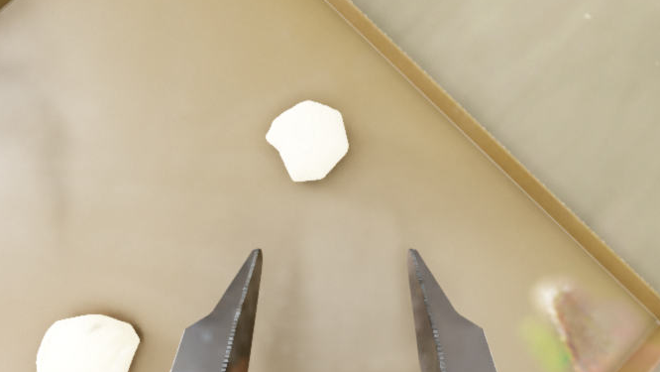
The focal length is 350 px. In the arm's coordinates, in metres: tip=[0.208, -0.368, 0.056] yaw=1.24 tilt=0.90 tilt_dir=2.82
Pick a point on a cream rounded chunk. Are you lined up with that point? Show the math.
Cream rounded chunk: pixel (307, 126)
Where the gripper would land if lowered straight down: (337, 253)
Offset right in the image ≈ -0.014 m
Offset up in the image ≈ 0.060 m
Image right, in the arm's axes = (cos(yaw), sin(yaw)) = (cos(1.24), sin(1.24)) = (0.325, 0.946)
Image up, in the arm's axes = (-sin(yaw), cos(yaw)) = (-0.946, 0.325)
Move = offset right · image right + offset up · image up = -0.014 · (0.325, 0.946) + 0.060 · (-0.946, 0.325) = (-0.061, 0.006) m
Goal = tip + move = (0.208, -0.368) + (-0.061, 0.006) = (0.147, -0.362) m
Length of the move = √((-0.061)² + 0.006²) = 0.061 m
Lined up (within 0.02 m)? 0.061 ≥ 0.02, so no
